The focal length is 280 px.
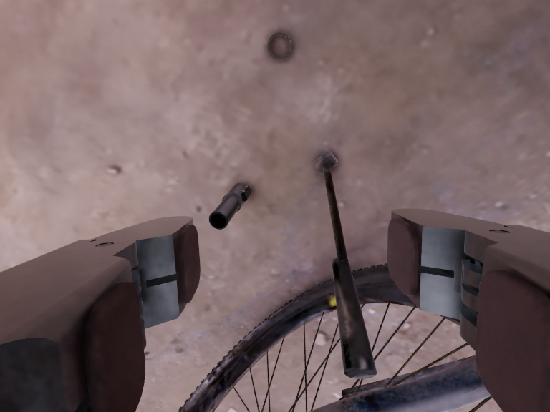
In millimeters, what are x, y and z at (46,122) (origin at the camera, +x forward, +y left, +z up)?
(523, 427, 156)

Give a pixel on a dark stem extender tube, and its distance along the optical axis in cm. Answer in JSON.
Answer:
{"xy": [228, 208], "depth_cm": 41.8}

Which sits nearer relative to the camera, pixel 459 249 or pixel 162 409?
pixel 459 249

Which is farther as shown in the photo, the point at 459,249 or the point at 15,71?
the point at 15,71

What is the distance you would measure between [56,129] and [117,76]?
0.567 feet

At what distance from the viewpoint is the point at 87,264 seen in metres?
0.068

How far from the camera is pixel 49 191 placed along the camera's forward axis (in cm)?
58.7

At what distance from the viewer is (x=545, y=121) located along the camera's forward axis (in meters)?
0.375

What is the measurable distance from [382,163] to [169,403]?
899 mm

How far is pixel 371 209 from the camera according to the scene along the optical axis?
1.567 ft

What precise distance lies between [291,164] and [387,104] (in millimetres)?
171

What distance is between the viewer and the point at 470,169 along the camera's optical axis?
1.377 feet

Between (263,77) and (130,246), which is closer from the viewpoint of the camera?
(130,246)

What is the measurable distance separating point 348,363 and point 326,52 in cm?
39.1

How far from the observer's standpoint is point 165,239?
0.336 feet

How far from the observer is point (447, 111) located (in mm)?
397

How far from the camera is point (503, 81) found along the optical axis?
0.368 metres

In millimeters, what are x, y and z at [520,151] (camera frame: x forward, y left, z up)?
(395, -347, 77)
